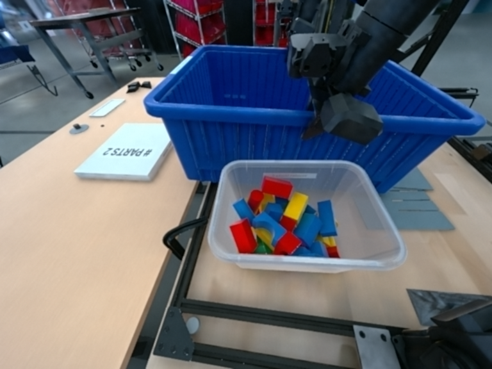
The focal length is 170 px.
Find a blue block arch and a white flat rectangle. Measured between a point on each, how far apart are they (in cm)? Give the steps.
Blue block arch: pixel (264, 221), depth ≈ 30.1 cm
White flat rectangle: pixel (108, 109), depth ≈ 88.3 cm
Difference across the image ≈ 87.0 cm
Depth difference = 88.3 − 30.1 = 58.2 cm
Distance = √(difference across the image² + depth difference²) = √(87.0² + 58.2²) = 104.7 cm
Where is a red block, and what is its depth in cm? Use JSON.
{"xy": [283, 244], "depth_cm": 27.3}
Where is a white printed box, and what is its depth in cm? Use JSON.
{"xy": [123, 154], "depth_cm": 58.0}
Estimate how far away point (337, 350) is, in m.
0.263
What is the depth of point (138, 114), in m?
0.829
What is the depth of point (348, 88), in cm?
20.9
